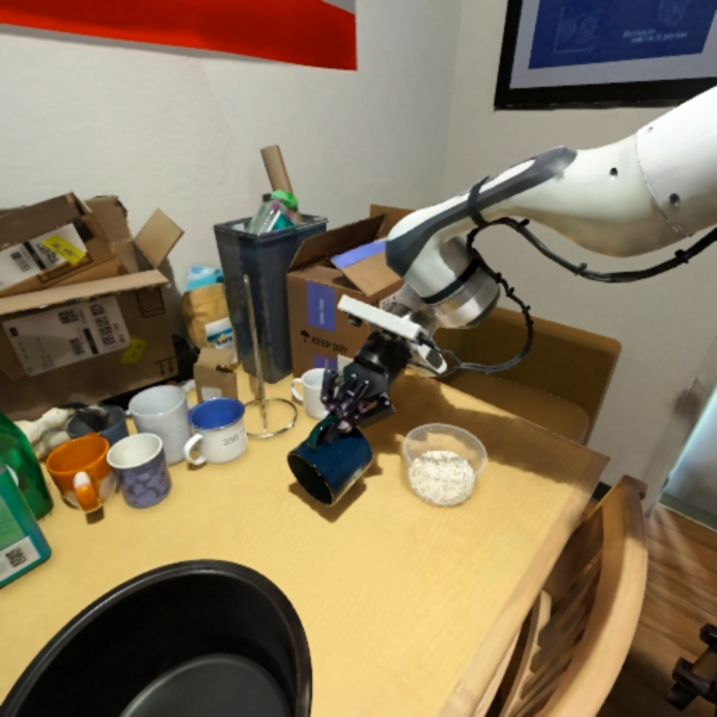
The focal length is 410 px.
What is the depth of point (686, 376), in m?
1.299
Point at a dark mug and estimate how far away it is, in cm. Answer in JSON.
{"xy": [343, 469], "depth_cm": 58.4}
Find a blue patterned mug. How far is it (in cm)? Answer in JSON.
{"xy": [125, 461], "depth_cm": 67.2}
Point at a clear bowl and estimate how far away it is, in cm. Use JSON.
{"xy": [422, 479], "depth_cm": 64.9}
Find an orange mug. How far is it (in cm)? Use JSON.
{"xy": [87, 455], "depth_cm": 68.0}
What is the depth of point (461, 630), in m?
0.504
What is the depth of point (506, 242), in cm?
154.2
